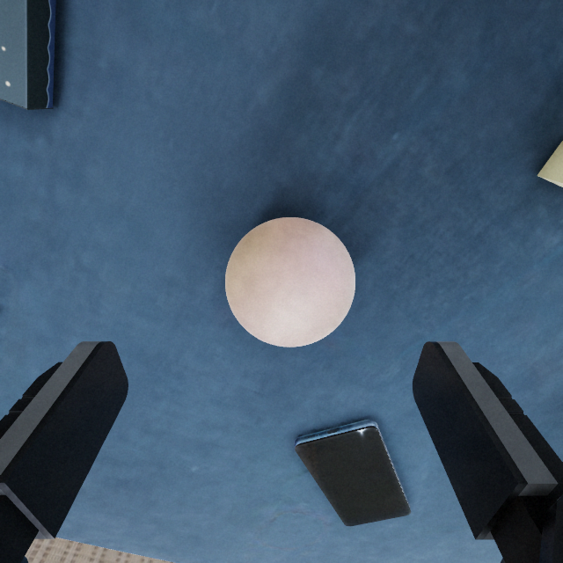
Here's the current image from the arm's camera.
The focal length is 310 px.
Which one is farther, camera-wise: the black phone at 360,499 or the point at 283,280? the black phone at 360,499
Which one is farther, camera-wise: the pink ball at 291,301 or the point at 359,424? the point at 359,424
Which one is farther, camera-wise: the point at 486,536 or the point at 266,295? the point at 266,295
